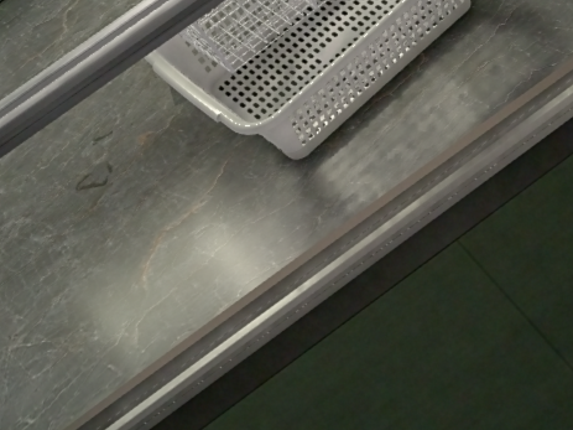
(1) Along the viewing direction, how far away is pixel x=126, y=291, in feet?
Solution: I'd say 5.9 ft.
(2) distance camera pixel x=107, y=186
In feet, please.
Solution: Somewhere near 6.2 ft.
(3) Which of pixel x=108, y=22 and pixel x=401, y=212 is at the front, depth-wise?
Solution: Pixel x=401, y=212 is closer to the camera.
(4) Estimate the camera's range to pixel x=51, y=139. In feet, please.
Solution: Approximately 6.5 ft.
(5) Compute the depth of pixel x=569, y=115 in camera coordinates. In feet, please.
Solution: Pixel x=569, y=115 sits about 5.7 ft away.
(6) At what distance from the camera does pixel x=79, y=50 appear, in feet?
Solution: 4.6 ft.
